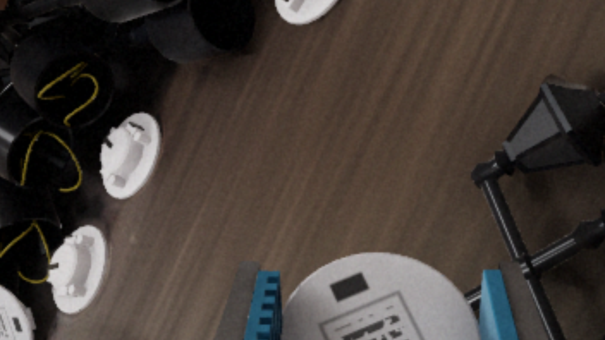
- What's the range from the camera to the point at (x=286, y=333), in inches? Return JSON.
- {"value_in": 6}
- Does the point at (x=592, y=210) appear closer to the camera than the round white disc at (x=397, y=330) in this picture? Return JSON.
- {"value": false}
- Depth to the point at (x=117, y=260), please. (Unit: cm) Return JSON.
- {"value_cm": 35}
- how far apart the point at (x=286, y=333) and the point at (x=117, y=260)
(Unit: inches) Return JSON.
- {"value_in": 8}
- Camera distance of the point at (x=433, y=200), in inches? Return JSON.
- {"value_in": 10}
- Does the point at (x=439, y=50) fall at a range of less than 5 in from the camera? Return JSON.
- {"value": false}
